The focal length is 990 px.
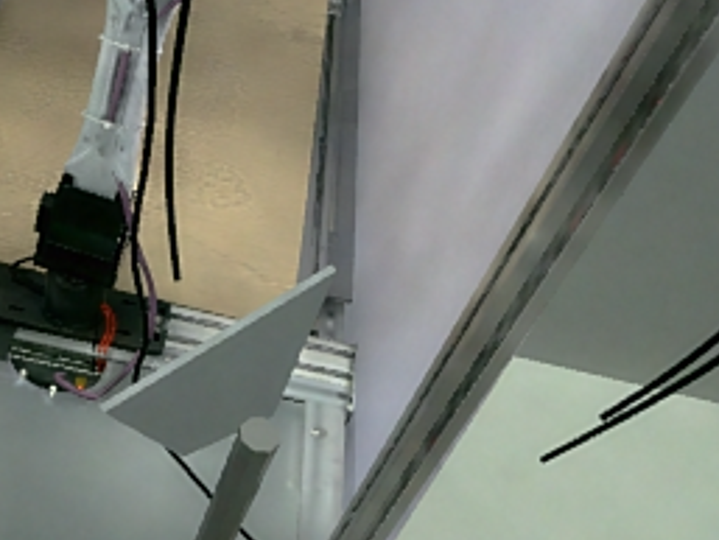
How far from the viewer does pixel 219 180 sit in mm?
1209

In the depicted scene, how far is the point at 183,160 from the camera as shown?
1213mm

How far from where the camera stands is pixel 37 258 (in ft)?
3.006

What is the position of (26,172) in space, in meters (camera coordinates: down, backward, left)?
(-0.114, -1.119, 0.386)

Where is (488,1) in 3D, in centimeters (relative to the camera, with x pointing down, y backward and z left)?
(-25.8, -102.2, -12.0)

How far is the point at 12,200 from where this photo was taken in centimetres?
108.3

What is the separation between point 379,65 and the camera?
53.69 inches

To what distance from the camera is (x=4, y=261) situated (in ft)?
3.347

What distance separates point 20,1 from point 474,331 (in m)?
0.989

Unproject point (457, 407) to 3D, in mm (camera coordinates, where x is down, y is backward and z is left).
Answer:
(90, -652, -62)

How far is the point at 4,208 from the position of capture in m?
1.071

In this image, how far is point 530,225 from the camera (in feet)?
1.846

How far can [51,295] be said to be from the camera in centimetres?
93.8
